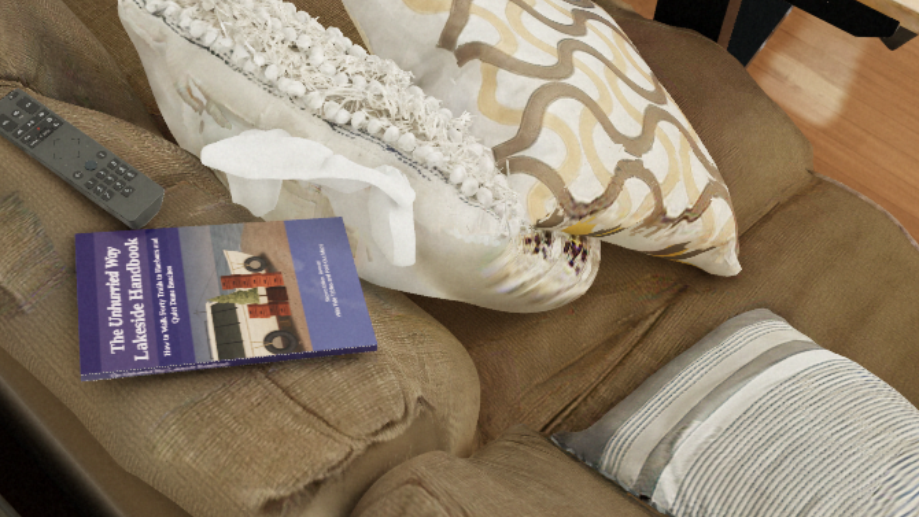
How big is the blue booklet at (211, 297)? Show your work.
Actual size ≈ 22.7 cm
Edge pixels: (78, 307), (360, 287)
Size in the image = √((360 - 78)² + (307 - 287)²) = 283 px
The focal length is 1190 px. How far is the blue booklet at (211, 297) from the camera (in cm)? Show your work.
Depth = focal length · actual size / size in the image = 1190 · 22.7 / 283 = 95.5 cm
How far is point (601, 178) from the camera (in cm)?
119.5
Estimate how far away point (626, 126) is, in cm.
126.9
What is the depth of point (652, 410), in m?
1.271
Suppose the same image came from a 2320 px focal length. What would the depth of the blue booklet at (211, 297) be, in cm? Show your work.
Depth = focal length · actual size / size in the image = 2320 · 22.7 / 283 = 186.1 cm
